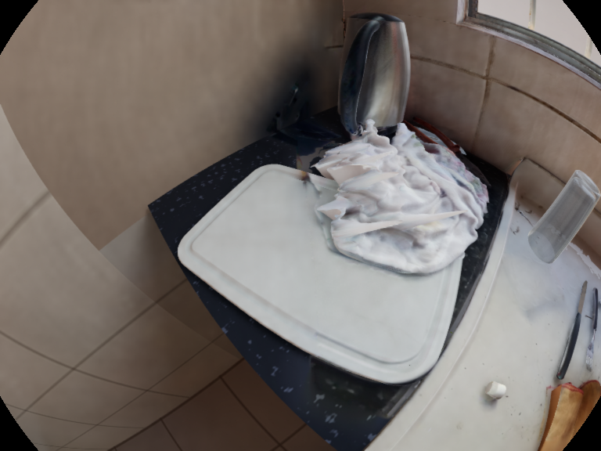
1. Please report the distance between the lens and the white towel at pixel (424, 205).
26.2 centimeters
2. If I'm looking through this camera, how far away is the point at (351, 327)?
19.6 centimeters
3. Need depth of the point at (115, 242) from the camera.
32.8 centimeters
